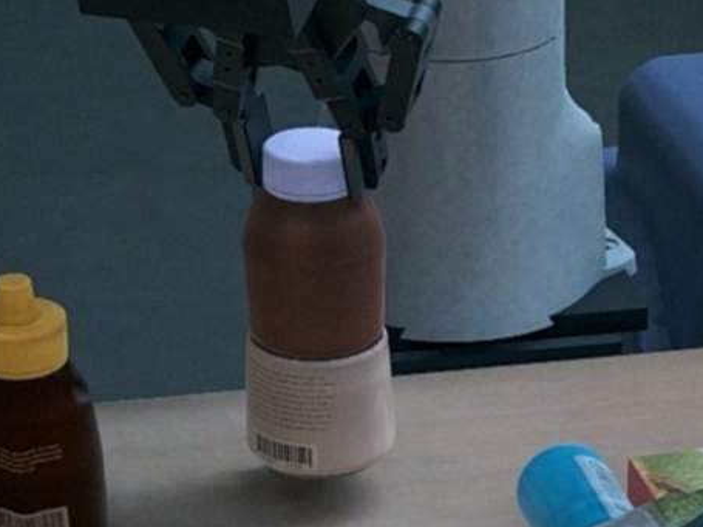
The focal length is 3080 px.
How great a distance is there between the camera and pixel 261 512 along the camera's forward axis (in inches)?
53.71

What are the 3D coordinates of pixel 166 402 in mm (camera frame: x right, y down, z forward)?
(-88, 66, 1464)

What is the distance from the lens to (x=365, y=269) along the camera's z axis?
1318 mm

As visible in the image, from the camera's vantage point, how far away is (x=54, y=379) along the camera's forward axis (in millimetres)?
1299

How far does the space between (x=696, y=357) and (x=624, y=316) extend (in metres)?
0.047

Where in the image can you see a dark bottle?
(59, 518)

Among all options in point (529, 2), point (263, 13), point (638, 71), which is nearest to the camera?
point (263, 13)

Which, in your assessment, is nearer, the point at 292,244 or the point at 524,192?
the point at 292,244

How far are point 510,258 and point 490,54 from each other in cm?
10.5

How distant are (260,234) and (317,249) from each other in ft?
0.089

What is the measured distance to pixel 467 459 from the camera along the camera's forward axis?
1.406 meters

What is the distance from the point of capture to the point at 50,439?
129.7cm

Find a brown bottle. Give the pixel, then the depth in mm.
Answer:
(322, 268), 1308 mm

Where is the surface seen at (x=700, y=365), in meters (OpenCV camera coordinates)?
(0.168, 0.049, 1.490)

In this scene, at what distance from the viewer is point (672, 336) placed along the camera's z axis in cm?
172.0

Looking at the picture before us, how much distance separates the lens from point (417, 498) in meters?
1.374

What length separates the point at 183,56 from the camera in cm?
131.3

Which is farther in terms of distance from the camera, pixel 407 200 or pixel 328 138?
pixel 407 200

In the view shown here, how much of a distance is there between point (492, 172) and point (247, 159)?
8.04 inches
